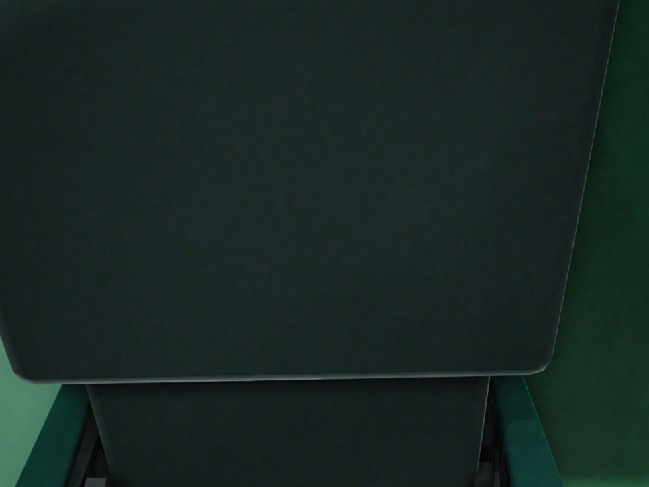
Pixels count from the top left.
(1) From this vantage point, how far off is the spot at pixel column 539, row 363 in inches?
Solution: 2.5 inches
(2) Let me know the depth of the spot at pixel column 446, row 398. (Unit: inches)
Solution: 2.9 inches
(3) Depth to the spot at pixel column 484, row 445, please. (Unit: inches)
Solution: 3.3 inches
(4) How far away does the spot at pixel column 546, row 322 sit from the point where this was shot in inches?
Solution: 2.4 inches
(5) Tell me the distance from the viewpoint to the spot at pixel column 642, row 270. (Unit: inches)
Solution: 4.1 inches
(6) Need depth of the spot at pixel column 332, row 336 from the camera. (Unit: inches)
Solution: 2.5 inches
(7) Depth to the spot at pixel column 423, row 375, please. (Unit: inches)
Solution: 2.6 inches
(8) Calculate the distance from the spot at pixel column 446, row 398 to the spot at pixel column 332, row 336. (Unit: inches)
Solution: 0.6 inches
